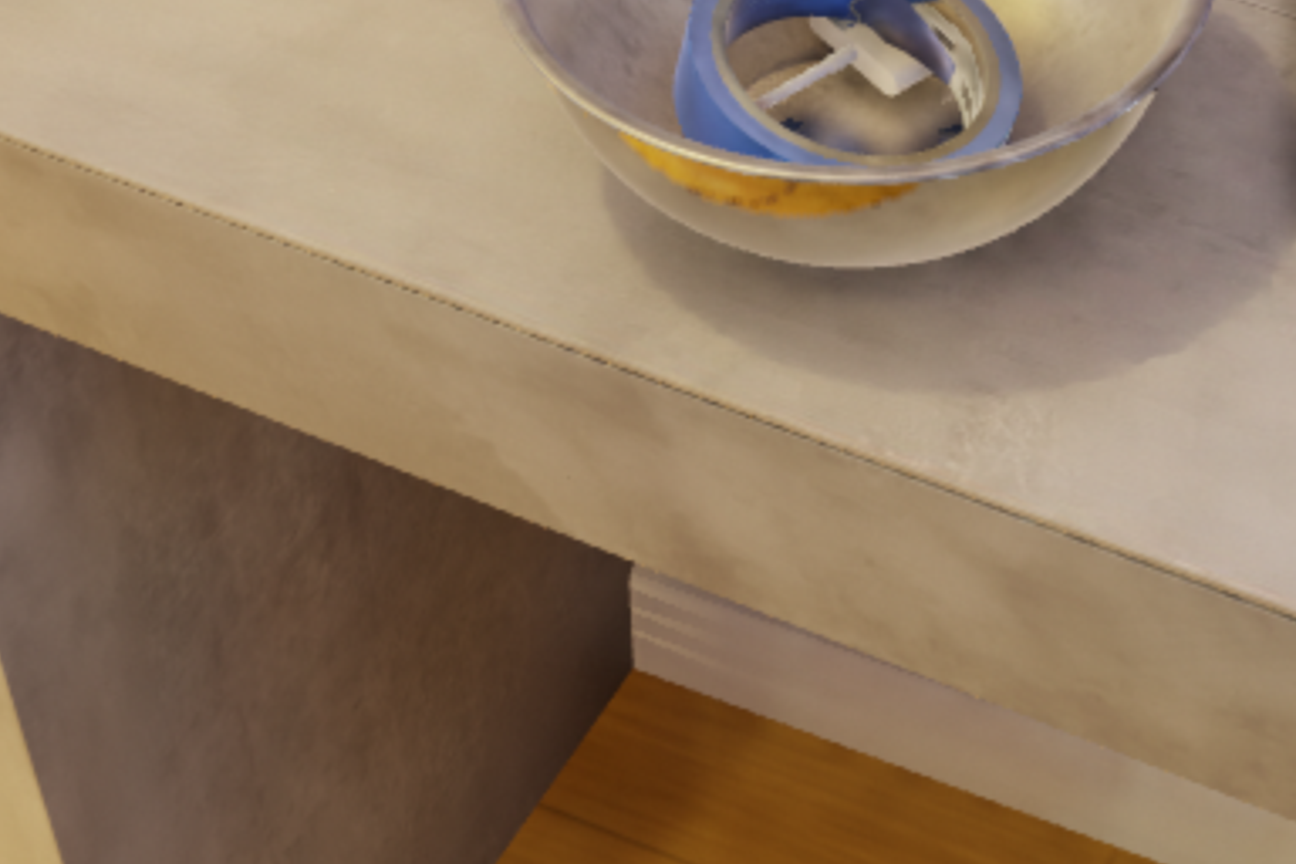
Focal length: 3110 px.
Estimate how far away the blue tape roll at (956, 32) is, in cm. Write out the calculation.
Real size ≈ 9.8 cm
Edges: (681, 48), (1015, 48)
Apparent size = 1015 − 681 = 334 px
Distance = focal length × real size / apparent size = 3110 × 9.8 / 334 = 91.3 cm
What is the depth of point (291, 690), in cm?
135.6
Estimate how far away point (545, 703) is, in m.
1.639
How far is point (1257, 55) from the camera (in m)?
0.936
